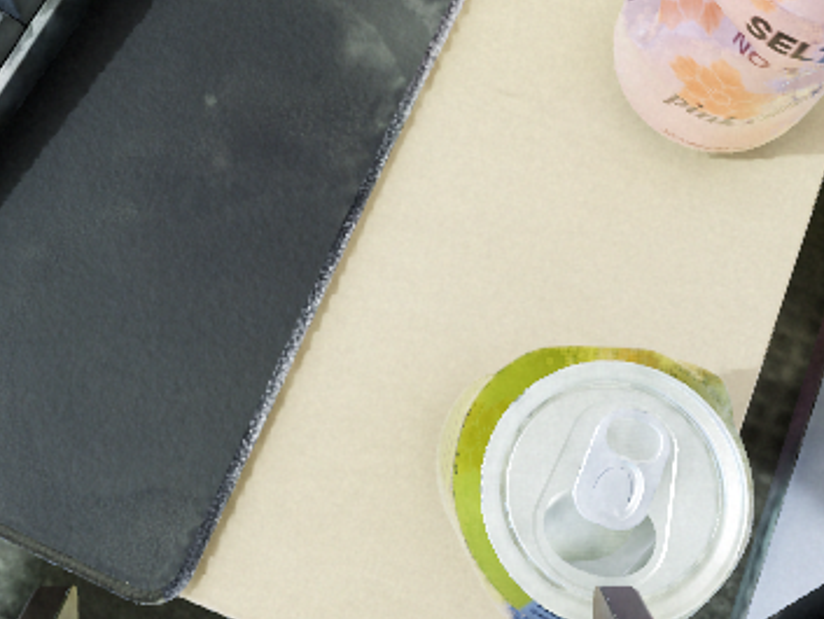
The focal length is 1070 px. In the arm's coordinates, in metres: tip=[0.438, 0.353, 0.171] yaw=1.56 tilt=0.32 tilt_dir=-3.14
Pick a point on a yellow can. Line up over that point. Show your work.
Yellow can: pixel (661, 461)
Where the gripper would land: (333, 523)
Error right in the picture ≈ 0.067 m
Error up in the picture ≈ 0.025 m
Picture right, in the arm's axes = (cos(yaw), sin(yaw)) = (cos(1.56), sin(1.56)) = (0.011, 1.000)
Picture up, in the arm's axes = (-sin(yaw), cos(yaw)) = (-1.000, 0.011)
Move = error right × picture right + error up × picture up = 0.067 × (0.011, 1.000) + 0.025 × (-1.000, 0.011) = (-0.024, 0.067) m
Goal = tip + move = (0.438, 0.353) + (-0.024, 0.067) = (0.414, 0.420) m
Distance to move = √((-0.024)² + 0.067²) = 0.071 m
Already lined up (within 0.02 m)? 0.071 ≥ 0.02, so no
